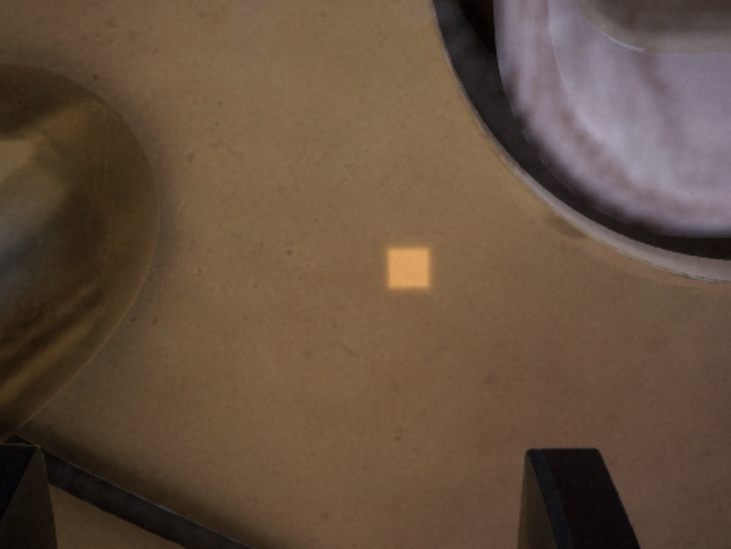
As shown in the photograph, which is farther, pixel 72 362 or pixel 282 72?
pixel 282 72

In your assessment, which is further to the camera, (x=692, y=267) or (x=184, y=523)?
(x=184, y=523)

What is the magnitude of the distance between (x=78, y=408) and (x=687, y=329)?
0.189 meters

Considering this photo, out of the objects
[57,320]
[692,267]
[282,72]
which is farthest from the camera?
[692,267]

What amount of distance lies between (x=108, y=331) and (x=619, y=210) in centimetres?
16.2

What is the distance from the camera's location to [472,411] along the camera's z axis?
1.016 ft

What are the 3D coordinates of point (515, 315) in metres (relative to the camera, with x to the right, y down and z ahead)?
(0.044, 0.012, 0.298)

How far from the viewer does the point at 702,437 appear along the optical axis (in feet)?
1.011

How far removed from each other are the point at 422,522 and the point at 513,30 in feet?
0.515

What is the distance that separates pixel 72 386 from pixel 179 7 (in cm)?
12.4

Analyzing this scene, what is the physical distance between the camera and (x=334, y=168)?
285 millimetres

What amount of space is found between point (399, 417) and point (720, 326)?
0.326ft

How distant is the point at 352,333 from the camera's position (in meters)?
0.303

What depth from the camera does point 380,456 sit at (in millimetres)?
317

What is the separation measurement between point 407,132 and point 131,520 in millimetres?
149

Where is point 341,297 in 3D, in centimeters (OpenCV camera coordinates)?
(-0.7, 0.7, 29.9)

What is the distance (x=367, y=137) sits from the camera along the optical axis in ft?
0.924

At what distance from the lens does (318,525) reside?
327 millimetres

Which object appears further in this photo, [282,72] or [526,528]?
[282,72]

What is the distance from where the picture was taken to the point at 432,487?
0.320 metres

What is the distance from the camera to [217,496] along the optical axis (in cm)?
32.6

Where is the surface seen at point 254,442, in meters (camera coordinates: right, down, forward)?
(-0.035, 0.053, 0.318)

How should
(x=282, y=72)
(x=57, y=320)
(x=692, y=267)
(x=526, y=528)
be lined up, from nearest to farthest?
(x=526, y=528) < (x=57, y=320) < (x=282, y=72) < (x=692, y=267)
